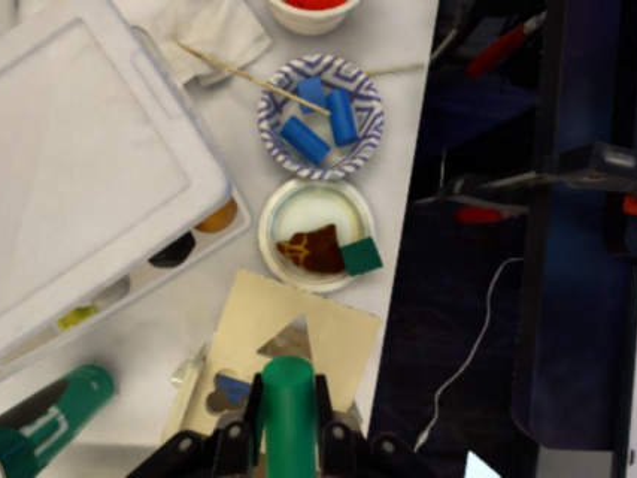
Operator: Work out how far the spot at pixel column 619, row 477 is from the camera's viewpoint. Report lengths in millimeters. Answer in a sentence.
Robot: Measured from the camera, the spot at pixel column 619, row 477 is 202 mm away.
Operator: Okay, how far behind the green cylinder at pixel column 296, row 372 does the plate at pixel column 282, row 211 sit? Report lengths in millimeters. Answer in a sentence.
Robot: The difference in camera distance, the plate at pixel column 282, row 211 minus the green cylinder at pixel column 296, row 372, is 175 mm.
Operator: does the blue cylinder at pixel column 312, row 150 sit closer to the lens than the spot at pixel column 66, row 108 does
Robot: No.
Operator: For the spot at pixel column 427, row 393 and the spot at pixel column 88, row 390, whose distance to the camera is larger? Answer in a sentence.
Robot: Comparing the spot at pixel column 427, row 393 with the spot at pixel column 88, row 390, the object at greater depth is the spot at pixel column 427, row 393.
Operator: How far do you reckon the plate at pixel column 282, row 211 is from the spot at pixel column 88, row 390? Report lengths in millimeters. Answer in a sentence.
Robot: The distance from the plate at pixel column 282, row 211 to the spot at pixel column 88, row 390 is 306 mm.
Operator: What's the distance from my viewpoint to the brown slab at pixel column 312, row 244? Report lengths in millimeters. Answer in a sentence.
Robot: The brown slab at pixel column 312, row 244 lies at roughly 301 mm from the camera.
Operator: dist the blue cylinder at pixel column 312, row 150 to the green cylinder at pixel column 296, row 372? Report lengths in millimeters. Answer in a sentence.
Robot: The straight-line distance between the blue cylinder at pixel column 312, row 150 and the green cylinder at pixel column 296, row 372 is 238 mm.
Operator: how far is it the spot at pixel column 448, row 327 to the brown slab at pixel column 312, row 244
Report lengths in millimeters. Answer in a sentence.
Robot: The distance of the spot at pixel column 448, row 327 from the brown slab at pixel column 312, row 244 is about 1139 mm.
